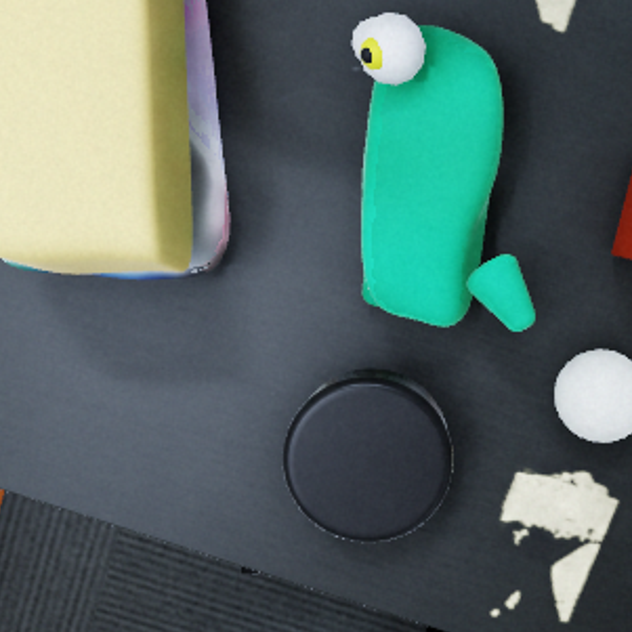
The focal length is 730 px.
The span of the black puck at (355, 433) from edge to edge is 7 centimeters.
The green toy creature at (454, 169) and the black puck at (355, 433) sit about 11 centimeters from each other.
